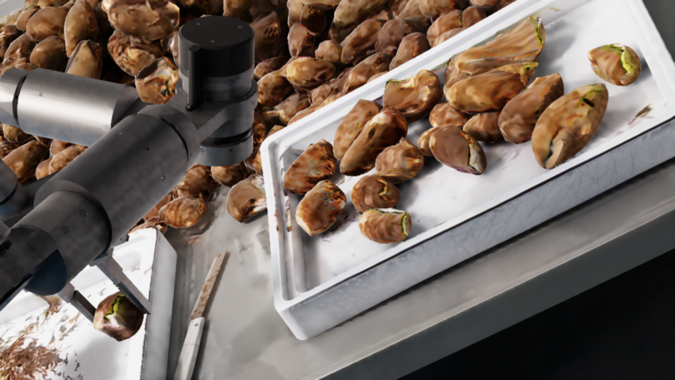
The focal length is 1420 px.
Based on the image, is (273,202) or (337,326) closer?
(337,326)

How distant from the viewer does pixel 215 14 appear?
71.32 inches

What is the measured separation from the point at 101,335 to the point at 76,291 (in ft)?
0.61

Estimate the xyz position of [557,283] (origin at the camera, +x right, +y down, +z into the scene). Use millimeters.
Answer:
(206, 88, 1336)

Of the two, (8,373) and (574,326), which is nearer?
(8,373)

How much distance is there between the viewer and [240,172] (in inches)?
66.56

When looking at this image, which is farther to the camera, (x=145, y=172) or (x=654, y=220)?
(x=654, y=220)

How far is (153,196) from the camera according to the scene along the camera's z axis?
3.485 ft

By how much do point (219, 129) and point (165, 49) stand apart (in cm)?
64.3

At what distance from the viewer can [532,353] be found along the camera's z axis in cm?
234.8

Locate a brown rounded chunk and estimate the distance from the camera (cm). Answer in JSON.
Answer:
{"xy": [123, 322], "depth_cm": 143.1}

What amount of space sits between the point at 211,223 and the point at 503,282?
44.5cm

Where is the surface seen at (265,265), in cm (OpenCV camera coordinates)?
(-7.9, 8.3, 156.8)

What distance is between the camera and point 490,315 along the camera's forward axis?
1.35 meters

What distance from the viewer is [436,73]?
1.59 metres

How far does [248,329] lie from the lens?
4.953 feet

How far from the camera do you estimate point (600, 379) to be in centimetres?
224.1

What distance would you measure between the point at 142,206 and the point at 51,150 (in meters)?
0.85
